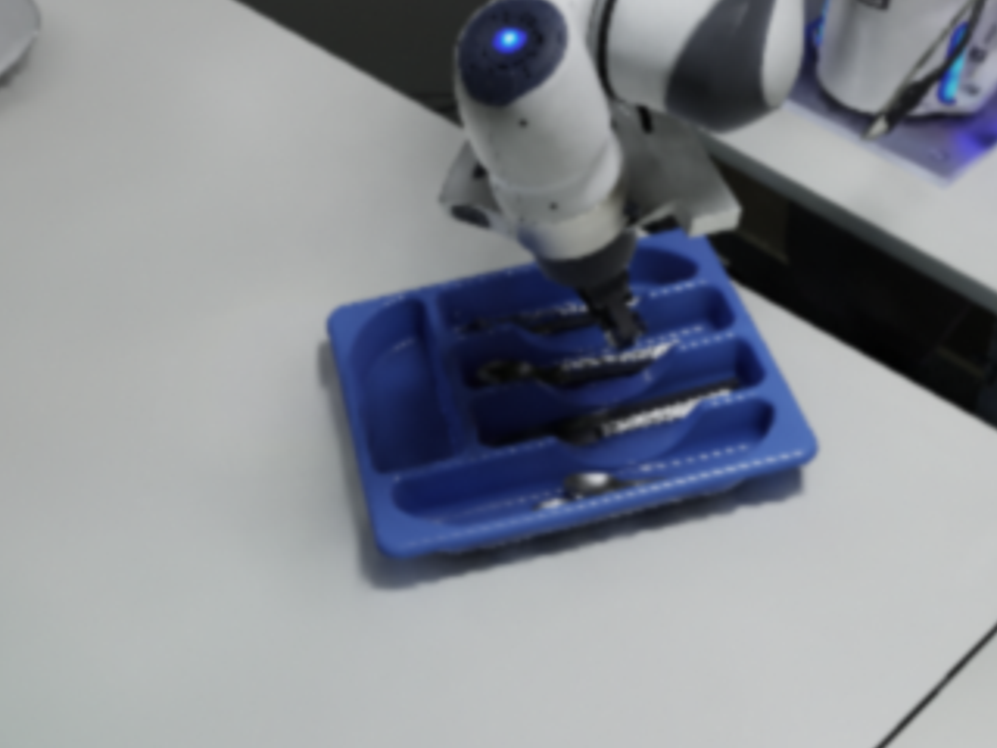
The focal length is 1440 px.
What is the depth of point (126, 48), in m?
1.744
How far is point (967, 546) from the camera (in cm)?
106.6
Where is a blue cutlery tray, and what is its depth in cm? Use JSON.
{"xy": [391, 416], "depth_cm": 124.6}
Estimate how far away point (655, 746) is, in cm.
99.2
